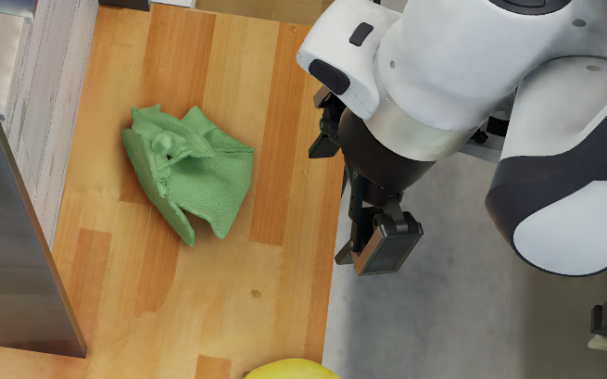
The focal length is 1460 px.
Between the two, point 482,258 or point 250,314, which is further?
point 482,258

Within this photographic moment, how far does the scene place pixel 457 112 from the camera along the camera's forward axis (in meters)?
0.932

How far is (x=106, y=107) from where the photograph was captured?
1.326m

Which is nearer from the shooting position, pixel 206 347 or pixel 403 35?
pixel 403 35

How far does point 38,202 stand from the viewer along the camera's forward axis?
1.182 metres

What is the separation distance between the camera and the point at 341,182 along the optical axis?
1321 mm

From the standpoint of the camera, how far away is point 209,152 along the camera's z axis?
1252 millimetres

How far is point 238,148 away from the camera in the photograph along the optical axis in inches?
51.33

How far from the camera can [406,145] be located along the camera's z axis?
969mm

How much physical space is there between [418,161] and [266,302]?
1.041 feet

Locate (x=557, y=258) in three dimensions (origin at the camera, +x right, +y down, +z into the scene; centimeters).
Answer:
(15.1, 4.1, 86.9)

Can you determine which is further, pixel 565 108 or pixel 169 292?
pixel 169 292

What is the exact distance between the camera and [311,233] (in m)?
1.300

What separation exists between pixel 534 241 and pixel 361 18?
0.213 m

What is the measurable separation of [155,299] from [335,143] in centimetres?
23.6

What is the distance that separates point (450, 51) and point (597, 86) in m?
0.090

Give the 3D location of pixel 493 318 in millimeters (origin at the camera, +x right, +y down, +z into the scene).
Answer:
(246, 167, 1890)
